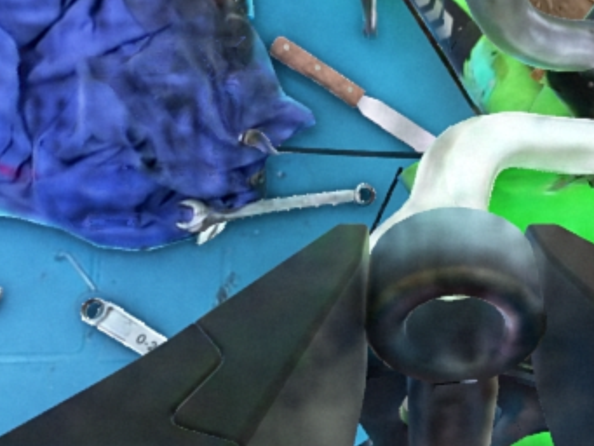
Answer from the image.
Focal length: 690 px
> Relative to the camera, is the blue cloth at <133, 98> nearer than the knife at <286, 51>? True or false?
True
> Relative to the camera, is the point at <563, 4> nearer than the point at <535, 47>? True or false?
False
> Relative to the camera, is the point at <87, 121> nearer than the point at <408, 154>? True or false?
False
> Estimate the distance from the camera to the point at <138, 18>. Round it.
Approx. 0.54 metres
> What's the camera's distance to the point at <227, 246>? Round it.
Approx. 0.56 metres
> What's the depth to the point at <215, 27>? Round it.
Approx. 0.54 metres
